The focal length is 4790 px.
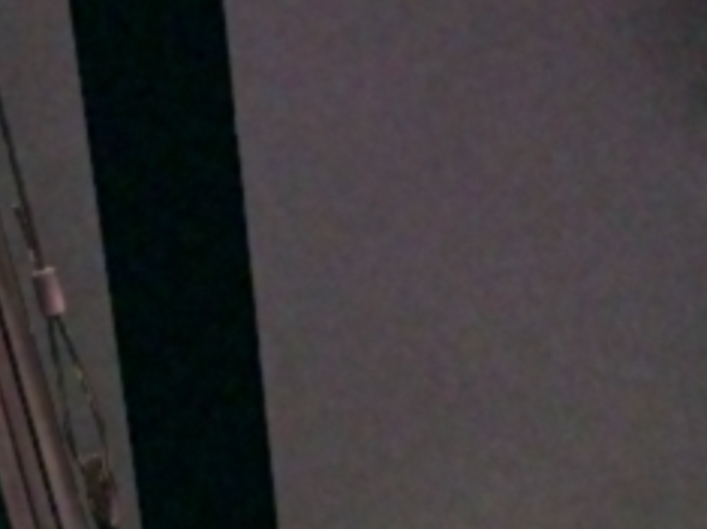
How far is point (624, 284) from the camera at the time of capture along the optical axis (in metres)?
1.319

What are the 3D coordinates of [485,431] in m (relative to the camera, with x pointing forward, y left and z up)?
(1.292, -0.036, -0.045)

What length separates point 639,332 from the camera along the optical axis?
1309mm

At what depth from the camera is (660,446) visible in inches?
50.62

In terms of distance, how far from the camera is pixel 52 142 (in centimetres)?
136.1

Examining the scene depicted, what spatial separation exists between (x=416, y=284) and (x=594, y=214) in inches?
2.14

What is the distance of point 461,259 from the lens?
52.27 inches

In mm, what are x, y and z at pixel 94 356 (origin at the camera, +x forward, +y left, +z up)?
(1315, 71, -25)

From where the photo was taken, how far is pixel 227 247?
0.721 meters

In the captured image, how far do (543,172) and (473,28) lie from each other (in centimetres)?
5.7

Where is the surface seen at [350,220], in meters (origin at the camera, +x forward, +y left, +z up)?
(1.338, 0.001, 0.012)

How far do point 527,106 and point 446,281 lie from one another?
6.6 centimetres

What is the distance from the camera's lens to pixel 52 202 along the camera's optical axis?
1.348 m

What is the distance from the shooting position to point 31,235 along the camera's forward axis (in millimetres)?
1025

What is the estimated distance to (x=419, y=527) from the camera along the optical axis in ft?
4.180
